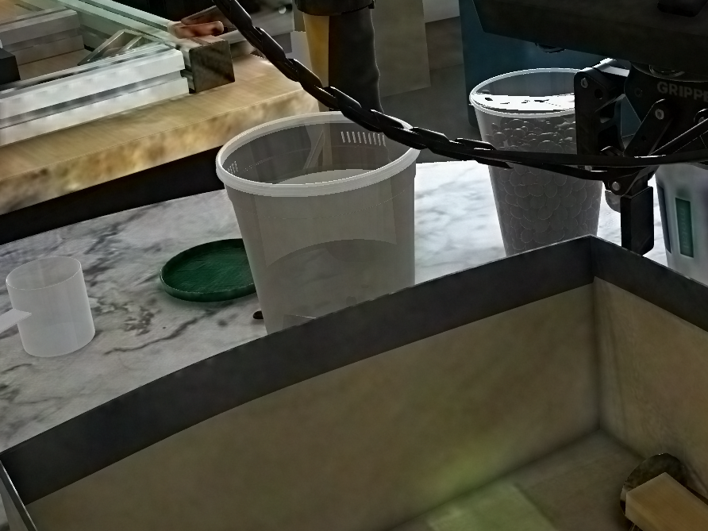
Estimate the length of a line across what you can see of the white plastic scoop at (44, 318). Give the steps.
True size ≈ 6.5 cm
Endpoints: (32, 261), (52, 356)
Size in pixels = √((52 - 32)² + (356 - 261)²) = 97 px
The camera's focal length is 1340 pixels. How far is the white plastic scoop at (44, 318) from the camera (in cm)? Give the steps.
Depth = focal length × true size / size in pixels = 1340 × 6.5 / 97 = 89.8 cm
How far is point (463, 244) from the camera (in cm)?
95.8
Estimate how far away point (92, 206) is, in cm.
106.8
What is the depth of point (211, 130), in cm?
110.2
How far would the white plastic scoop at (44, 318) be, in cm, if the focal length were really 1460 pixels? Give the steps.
Depth = focal length × true size / size in pixels = 1460 × 6.5 / 97 = 97.8 cm
